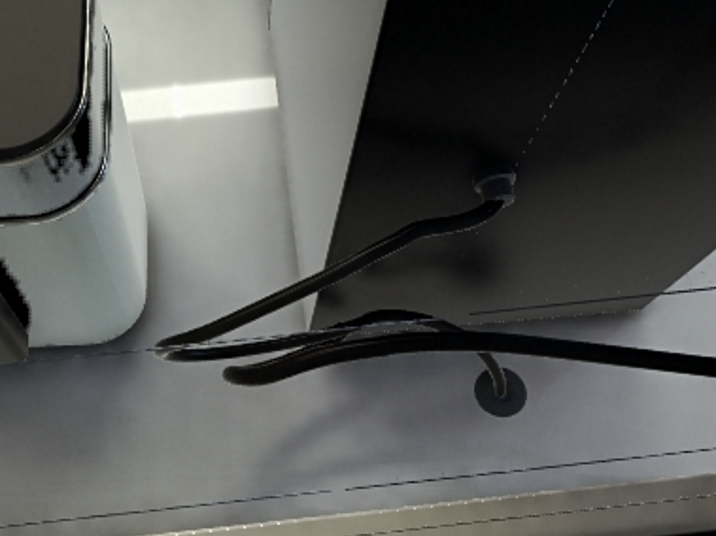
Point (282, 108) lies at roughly 54.9 centimetres from the camera.
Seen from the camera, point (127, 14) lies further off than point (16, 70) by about 28.0 centimetres.
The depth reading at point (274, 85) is 58.2 centimetres.
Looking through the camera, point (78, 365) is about 48.8 centimetres away.
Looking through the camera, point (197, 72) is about 57.9 centimetres away.
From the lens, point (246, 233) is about 53.6 centimetres away.
